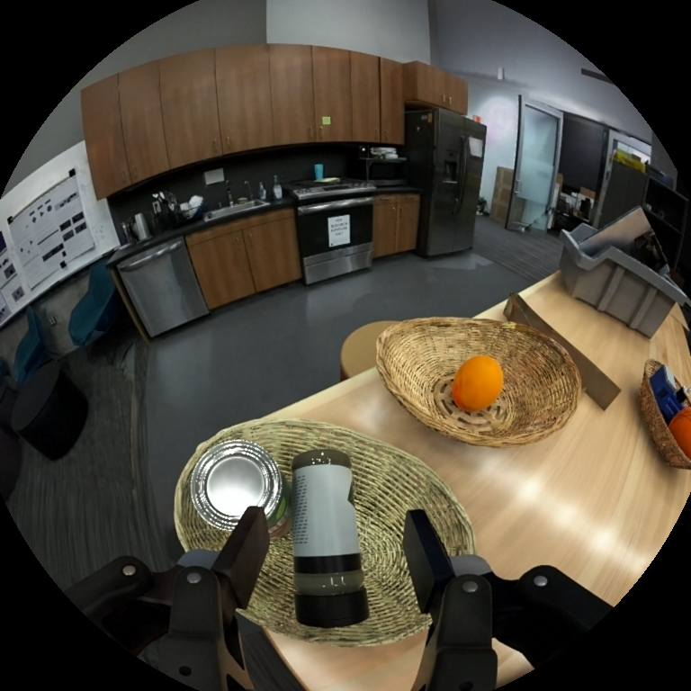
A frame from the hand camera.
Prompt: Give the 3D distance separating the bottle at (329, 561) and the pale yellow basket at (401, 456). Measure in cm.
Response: A straight line from the bottle at (329, 561) to the pale yellow basket at (401, 456) would be 9.8cm long.

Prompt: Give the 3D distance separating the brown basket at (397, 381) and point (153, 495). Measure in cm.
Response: A straight line from the brown basket at (397, 381) to point (153, 495) would be 153.4cm long.

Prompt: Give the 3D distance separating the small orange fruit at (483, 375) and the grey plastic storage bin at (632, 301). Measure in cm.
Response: A straight line from the small orange fruit at (483, 375) to the grey plastic storage bin at (632, 301) would be 58.5cm long.

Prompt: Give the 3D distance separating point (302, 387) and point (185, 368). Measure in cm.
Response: A straight line from point (302, 387) to point (185, 368) would be 94.5cm long.

